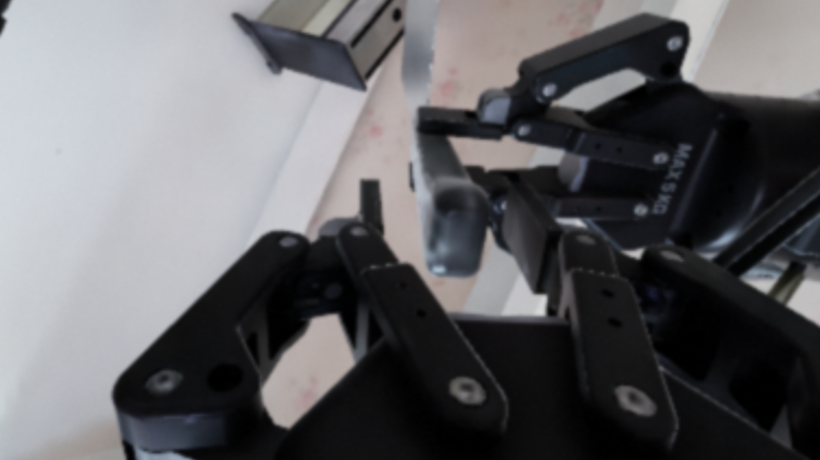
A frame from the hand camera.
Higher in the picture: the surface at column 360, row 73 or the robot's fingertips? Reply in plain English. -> The surface at column 360, row 73 is higher in the picture.
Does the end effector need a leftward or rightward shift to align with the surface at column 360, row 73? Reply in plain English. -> Should be left.
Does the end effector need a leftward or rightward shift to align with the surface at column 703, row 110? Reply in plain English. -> Should be right.
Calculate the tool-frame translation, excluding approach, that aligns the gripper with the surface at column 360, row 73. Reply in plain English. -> Go 36 mm left and 32 mm down.
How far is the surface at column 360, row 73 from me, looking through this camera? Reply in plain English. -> Roughly 594 mm.
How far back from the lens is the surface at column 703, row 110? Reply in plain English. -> Approximately 188 mm.
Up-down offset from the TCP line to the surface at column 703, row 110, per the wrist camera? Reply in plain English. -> That's 28 mm up, gripper frame.
